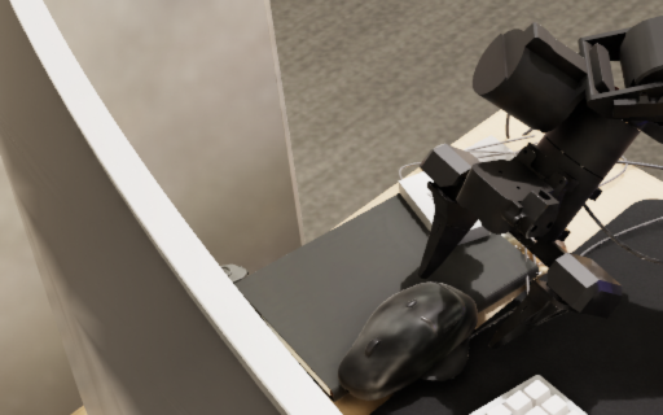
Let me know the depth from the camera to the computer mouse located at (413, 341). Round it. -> 1.0 m
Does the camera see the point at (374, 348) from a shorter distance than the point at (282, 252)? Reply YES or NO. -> YES
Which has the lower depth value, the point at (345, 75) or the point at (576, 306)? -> The point at (576, 306)
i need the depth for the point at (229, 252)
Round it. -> 1.3 m
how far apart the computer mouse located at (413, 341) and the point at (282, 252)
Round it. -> 0.4 m
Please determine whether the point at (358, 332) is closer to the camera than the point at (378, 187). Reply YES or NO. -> YES
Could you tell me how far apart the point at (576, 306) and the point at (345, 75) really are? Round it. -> 1.6 m
